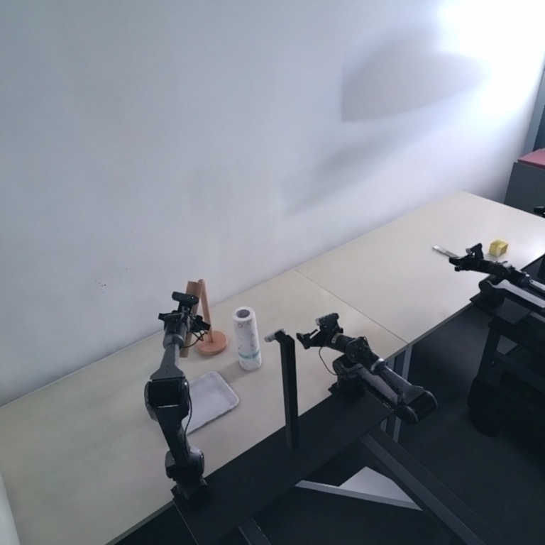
Tell me whether the surface at 372,53 is closer to the camera than the surface at 260,408. no
what is distance between the white paper towel roll at 249,333 and the surface at 72,463
Answer in meters. 0.70 m
What's the front-to-back distance from the surface at 230,472 to the surface at 518,477, relative to the camera, in meters? 0.74 m
What is the depth value of the white paper towel roll at 249,333, in meters? 1.65 m
Identify the one closer to the camera: the surface at 72,463 or the surface at 175,289. the surface at 72,463
From this vantage point, how far off is the surface at 111,196, in meters? 1.59 m
